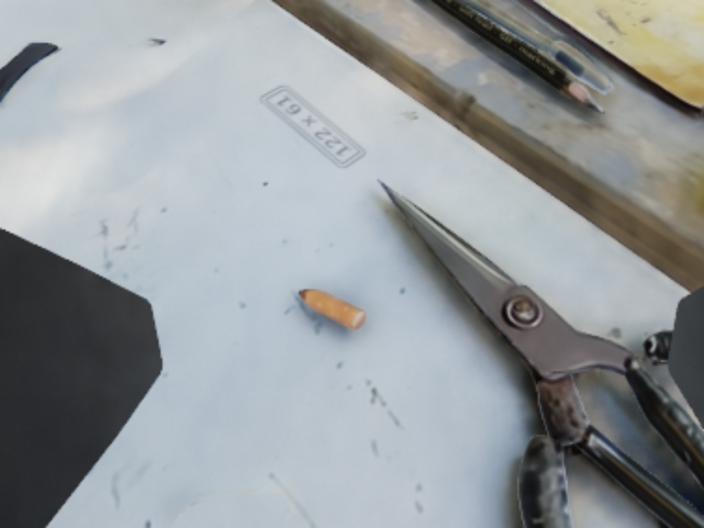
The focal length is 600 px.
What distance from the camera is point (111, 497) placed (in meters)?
0.216

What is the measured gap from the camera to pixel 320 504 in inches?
7.91

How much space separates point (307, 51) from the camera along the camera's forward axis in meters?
0.350

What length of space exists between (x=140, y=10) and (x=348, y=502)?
1.127 feet

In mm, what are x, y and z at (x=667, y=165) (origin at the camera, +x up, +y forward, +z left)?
(44, 247, -140)

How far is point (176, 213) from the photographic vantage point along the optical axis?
0.288 metres

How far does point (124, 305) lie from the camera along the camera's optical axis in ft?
0.266

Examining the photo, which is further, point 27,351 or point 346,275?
point 346,275

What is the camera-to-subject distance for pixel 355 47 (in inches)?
14.05

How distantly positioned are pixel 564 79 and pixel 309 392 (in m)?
0.188

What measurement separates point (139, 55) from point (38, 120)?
6.8cm

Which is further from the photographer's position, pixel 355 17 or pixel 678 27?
pixel 355 17

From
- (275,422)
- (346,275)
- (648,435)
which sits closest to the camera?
(648,435)

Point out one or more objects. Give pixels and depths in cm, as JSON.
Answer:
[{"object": "large scissors", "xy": [490, 284], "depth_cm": 22.5}, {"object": "yellowed board", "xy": [682, 17], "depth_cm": 29.6}, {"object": "black pencil", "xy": [577, 94], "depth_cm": 27.1}]

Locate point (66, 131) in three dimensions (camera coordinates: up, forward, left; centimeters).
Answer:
(7.1, 33.5, 14.9)

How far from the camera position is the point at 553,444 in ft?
0.608

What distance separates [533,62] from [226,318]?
19.1 centimetres

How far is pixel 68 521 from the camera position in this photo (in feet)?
0.702
